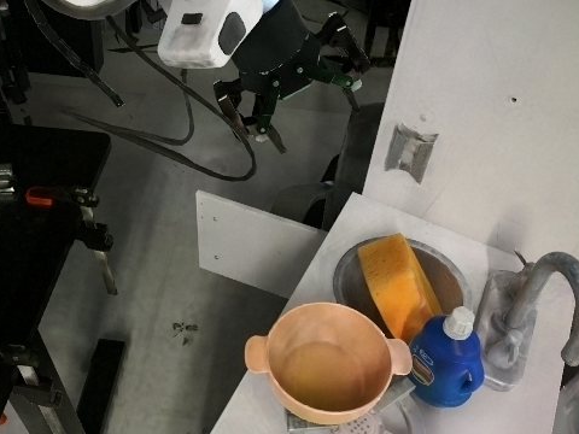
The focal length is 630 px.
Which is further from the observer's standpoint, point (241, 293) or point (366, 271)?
point (241, 293)

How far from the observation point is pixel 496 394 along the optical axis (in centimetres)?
66.0

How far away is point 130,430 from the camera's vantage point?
149.2 cm

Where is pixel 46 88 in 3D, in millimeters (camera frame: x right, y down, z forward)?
(-902, -477, 2325)

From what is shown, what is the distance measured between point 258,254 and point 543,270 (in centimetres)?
48.3

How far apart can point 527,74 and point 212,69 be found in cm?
197.7

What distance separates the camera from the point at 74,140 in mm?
1042

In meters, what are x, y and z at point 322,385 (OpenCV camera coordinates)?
(0.032, 0.163, 0.609)

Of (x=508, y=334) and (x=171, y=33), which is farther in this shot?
(x=508, y=334)

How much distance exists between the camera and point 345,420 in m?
0.556

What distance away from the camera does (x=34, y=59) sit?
7.671ft

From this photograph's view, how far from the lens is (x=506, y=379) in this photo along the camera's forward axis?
655 mm

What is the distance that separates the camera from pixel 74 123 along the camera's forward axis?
220.7cm

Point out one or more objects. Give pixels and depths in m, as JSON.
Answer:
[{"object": "tap spout", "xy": [560, 264], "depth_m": 0.585}, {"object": "orange block", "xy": [387, 275], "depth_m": 0.690}, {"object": "cabinet door", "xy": [273, 241], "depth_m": 0.962}, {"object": "pink orange bowl", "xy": [297, 355], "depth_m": 0.629}, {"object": "blue soap bottle", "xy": [432, 359], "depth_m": 0.597}, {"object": "tap knob", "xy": [509, 344], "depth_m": 0.638}]

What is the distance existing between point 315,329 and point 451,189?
260mm

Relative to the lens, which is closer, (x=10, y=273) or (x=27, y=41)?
(x=10, y=273)

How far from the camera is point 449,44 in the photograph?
25.49 inches

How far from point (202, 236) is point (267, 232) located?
0.128 meters
